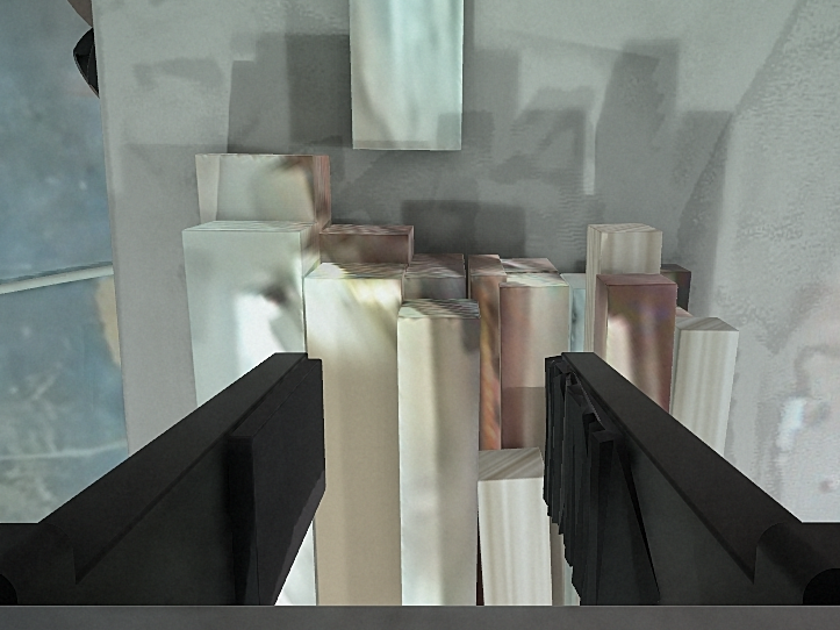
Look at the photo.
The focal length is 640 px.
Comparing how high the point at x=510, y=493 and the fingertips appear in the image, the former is lower.
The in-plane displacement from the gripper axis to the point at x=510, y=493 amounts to 0.022 m to the right and 0.044 m down.
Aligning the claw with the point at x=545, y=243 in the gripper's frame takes 0.041 m to the right and 0.030 m up.
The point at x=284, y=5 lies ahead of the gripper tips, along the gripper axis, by 0.124 m.
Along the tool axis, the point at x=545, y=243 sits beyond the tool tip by 0.131 m.
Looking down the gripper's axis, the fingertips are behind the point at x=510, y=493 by 0.066 m.
